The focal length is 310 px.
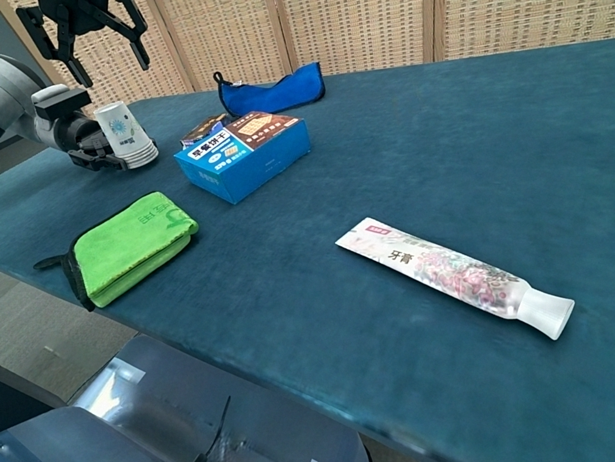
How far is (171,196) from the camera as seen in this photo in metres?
0.497

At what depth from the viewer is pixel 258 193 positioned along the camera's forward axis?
439 mm

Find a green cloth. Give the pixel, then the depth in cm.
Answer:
(94, 272), 34.3 cm

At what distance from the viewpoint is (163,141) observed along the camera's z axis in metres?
0.710

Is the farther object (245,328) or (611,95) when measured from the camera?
(611,95)

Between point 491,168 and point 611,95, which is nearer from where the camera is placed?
point 491,168

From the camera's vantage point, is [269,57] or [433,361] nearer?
[433,361]

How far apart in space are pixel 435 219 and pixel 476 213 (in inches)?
1.52

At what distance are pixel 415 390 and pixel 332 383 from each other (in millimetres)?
56

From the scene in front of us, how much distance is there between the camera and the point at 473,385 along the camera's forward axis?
0.656 ft

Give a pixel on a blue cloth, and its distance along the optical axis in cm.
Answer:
(308, 78), 67.8 cm

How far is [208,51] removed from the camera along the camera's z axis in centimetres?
123.3

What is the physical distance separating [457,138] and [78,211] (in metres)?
0.616

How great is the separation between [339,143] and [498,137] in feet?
0.707

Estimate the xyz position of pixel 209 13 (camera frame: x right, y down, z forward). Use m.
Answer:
(-0.355, -0.786, 1.132)

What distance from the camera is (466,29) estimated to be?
2.822 feet

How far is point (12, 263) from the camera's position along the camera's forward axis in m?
0.462

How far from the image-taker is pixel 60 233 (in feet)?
1.632

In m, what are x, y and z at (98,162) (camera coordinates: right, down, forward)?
(-0.384, -0.126, 0.576)
